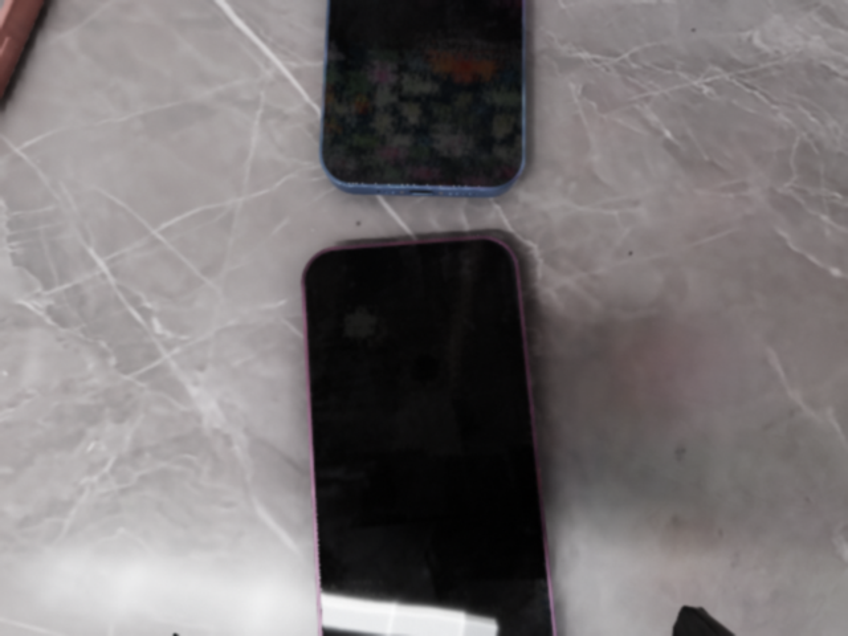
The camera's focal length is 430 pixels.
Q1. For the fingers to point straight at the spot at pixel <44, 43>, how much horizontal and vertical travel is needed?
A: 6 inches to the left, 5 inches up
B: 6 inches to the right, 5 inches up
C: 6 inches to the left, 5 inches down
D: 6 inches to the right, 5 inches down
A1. A

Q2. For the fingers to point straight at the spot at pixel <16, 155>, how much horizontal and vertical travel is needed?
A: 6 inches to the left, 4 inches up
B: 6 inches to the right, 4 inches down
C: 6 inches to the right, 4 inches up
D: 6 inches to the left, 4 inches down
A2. A

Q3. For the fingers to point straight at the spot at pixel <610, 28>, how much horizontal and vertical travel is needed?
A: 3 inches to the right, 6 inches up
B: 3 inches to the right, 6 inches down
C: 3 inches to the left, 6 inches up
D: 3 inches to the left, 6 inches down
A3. A

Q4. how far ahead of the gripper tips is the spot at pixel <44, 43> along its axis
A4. 5 inches

